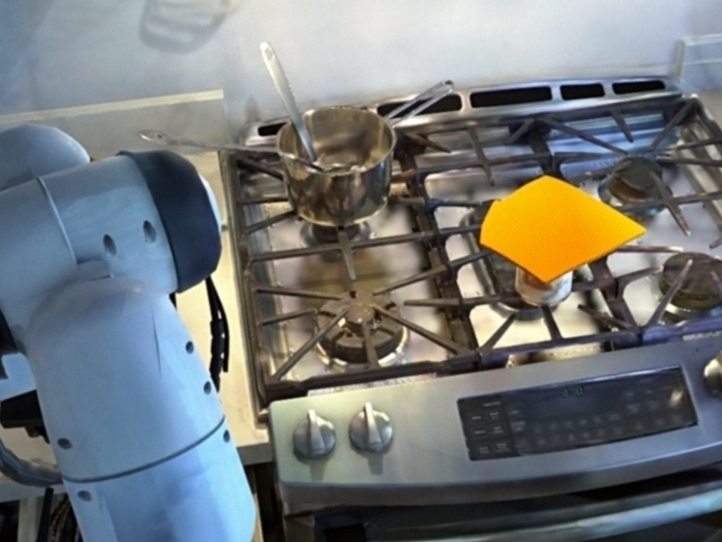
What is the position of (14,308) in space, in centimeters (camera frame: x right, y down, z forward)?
(-21.9, 2.4, 75.4)

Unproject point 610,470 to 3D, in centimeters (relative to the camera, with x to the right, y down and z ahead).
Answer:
(30.4, 24.3, 144.3)

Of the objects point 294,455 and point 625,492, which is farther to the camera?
point 625,492

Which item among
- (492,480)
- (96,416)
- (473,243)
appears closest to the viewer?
(96,416)

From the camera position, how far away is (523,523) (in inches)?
62.73

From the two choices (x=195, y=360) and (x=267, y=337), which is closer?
(x=195, y=360)

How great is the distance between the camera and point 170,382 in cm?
72.4

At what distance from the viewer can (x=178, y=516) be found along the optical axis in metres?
0.727

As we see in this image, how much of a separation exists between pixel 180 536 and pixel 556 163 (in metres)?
1.214

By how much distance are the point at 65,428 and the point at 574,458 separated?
85.3cm

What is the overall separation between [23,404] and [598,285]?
763 mm

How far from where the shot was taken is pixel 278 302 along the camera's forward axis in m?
1.691

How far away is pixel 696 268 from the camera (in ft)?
5.466

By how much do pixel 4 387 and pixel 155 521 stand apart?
48.0 cm

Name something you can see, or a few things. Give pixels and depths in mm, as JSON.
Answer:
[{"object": "slender grey utensil", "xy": [153, 134], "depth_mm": 1606}, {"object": "range knob", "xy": [717, 377], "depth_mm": 1479}, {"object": "orange-yellow pot holder", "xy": [535, 234], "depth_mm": 1496}]

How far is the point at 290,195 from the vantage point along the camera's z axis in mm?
1710

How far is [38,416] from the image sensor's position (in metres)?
1.252

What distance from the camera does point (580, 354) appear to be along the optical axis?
1597 millimetres
